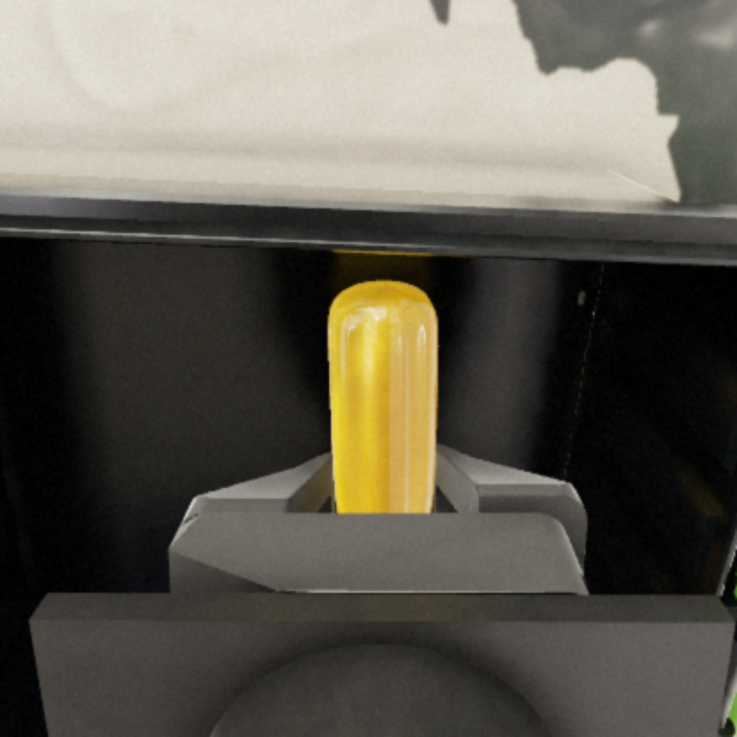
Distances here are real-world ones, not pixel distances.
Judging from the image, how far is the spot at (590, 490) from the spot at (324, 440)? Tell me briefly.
Best guess: 8.0 cm.
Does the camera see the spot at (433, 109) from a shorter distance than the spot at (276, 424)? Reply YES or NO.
YES
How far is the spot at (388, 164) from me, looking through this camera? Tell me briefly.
About 17.0 cm from the camera.
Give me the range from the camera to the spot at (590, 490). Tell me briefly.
Roughly 20.7 cm.
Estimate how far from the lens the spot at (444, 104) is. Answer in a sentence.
The depth is 17.4 cm.
